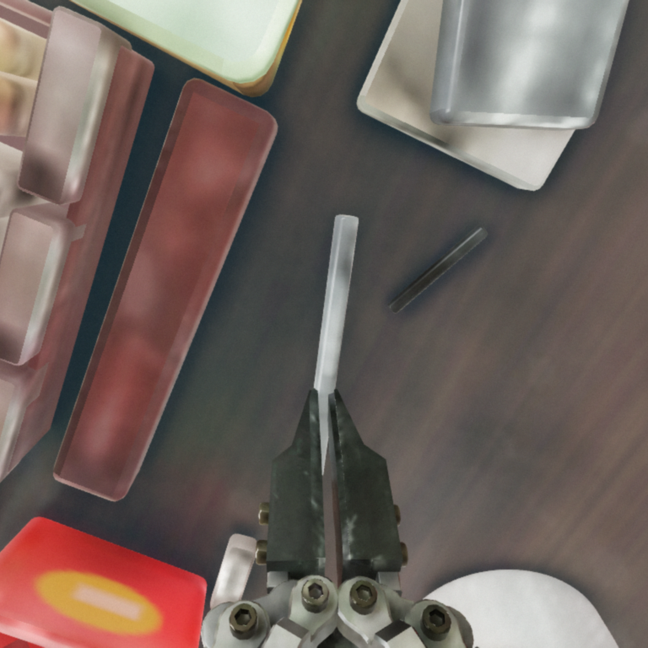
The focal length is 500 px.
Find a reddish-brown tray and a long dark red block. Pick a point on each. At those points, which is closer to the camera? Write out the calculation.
Reddish-brown tray: pixel (78, 121), depth ≈ 12.6 cm
Long dark red block: pixel (104, 450), depth ≈ 17.7 cm
Compare the depths: 12.6 < 17.7
Closer to the camera: reddish-brown tray
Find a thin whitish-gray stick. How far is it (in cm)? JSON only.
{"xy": [340, 282], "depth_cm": 14.0}
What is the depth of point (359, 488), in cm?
11.6
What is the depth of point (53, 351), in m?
0.169
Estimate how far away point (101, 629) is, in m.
0.180
